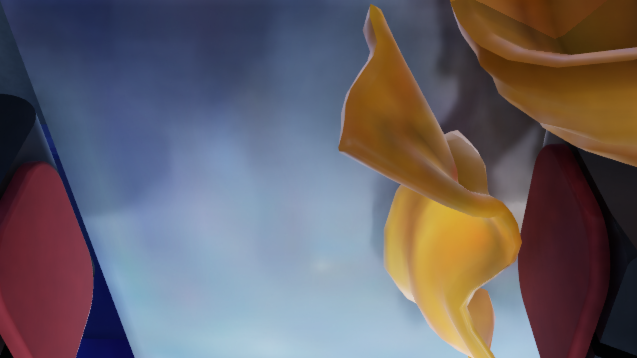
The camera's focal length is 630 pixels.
How much more depth does the twisted yellow-orange strip at <443, 243> have than the surface at <398, 98>?
a) 0.043 m
b) 0.084 m
a
Quick one: depth of the surface at <558, 103>?
a) 0.087 m
b) 0.124 m
c) 0.061 m
d) 0.178 m
c
Is the surface at <631, 253> more than 0.2 m from where the picture was taken?
a) No
b) Yes
a
How much distance lies between the surface at <468, 34> and the surface at <3, 316>, point to point?
a) 0.298 m
b) 0.073 m
c) 0.036 m
d) 0.147 m
b
depth from camera for the surface at <468, 34>
a) 0.069 m
b) 0.435 m
c) 0.128 m
d) 0.236 m
a
what's the real distance the surface at <631, 253> to the twisted yellow-orange strip at <443, 243>
a) 0.028 m
b) 0.044 m
b
Report the depth value at the surface at <589, 43>.
a) 0.021 m
b) 0.039 m
c) 0.074 m
d) 0.137 m
c
